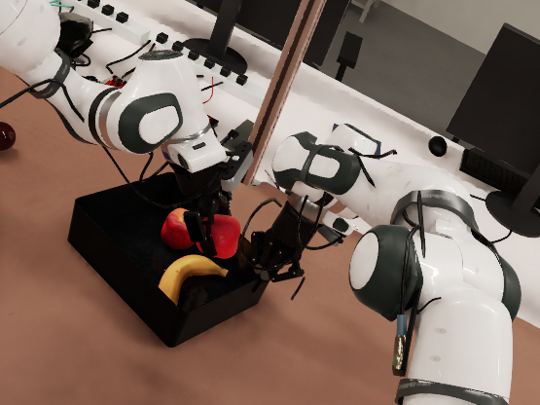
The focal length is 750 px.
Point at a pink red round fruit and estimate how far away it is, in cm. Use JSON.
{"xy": [220, 235], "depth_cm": 131.8}
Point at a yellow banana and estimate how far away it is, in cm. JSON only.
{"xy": [201, 265], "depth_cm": 145.2}
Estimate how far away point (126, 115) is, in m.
1.105
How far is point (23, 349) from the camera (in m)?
1.194
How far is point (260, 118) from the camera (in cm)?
167.1
